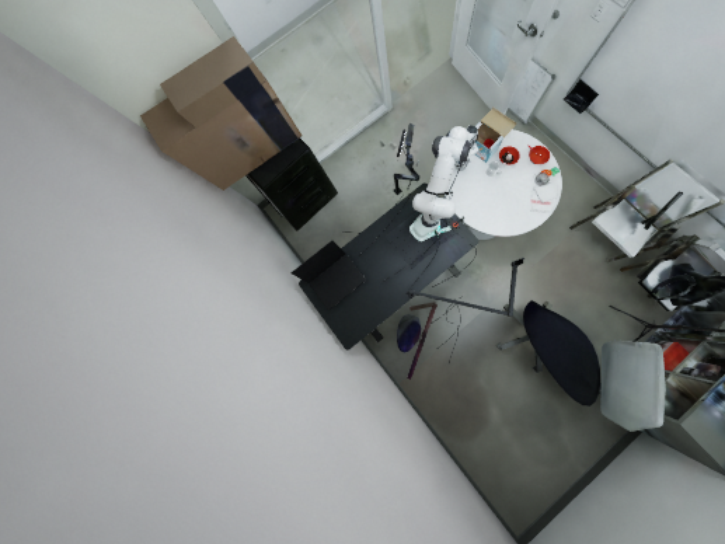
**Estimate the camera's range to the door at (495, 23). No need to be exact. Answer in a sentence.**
It's 2.2 m away.

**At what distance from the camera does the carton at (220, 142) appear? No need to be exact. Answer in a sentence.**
It's roughly 1.9 m from the lens.

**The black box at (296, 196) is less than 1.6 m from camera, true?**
No.

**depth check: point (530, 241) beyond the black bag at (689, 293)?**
Yes.

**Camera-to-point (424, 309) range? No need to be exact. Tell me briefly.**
2.8 m or so.

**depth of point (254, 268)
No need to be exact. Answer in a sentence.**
Its depth is about 1.8 m.

